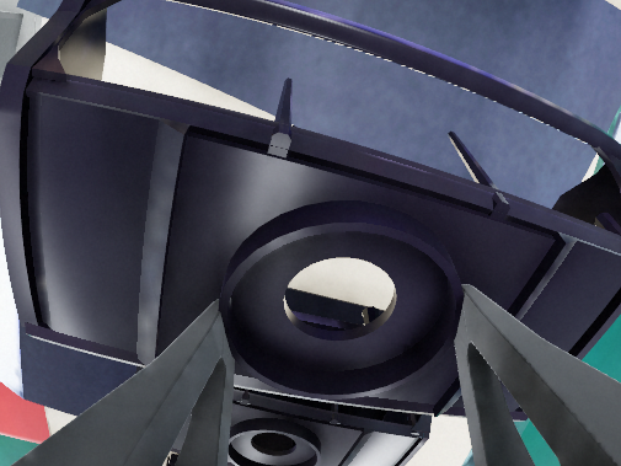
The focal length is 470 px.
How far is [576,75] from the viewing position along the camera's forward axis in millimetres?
259

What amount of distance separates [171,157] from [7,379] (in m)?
0.352

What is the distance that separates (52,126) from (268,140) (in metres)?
0.048

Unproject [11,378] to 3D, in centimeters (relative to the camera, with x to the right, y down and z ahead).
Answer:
(-25.2, 11.7, 32.2)

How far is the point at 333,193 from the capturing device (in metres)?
0.099

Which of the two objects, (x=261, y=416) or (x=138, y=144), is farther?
(x=261, y=416)

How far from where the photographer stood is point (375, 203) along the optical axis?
0.331 ft

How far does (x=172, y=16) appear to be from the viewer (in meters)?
0.239

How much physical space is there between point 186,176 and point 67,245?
0.039 metres

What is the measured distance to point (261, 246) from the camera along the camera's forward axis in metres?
0.096

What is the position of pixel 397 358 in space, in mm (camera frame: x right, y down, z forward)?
(25, 36, 129)

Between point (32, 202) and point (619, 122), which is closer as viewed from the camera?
point (32, 202)

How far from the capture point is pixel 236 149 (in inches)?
3.67

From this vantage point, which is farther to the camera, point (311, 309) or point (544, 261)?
point (311, 309)

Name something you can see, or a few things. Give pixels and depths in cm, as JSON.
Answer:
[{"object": "black fan housing", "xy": [121, 177], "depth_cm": 9.6}]

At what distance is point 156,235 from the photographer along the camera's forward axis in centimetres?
10.2

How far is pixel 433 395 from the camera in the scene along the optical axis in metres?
0.142

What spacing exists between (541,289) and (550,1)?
223mm
